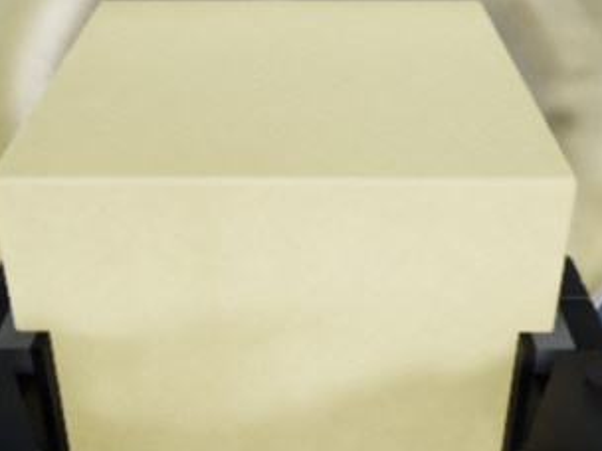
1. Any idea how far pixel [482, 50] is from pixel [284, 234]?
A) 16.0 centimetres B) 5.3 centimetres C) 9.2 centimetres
B)
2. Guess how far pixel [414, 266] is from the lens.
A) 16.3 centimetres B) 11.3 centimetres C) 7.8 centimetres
B)
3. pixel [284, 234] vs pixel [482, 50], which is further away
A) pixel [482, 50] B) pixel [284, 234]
A)
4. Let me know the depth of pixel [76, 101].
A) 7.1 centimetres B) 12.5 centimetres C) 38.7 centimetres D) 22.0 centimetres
B)
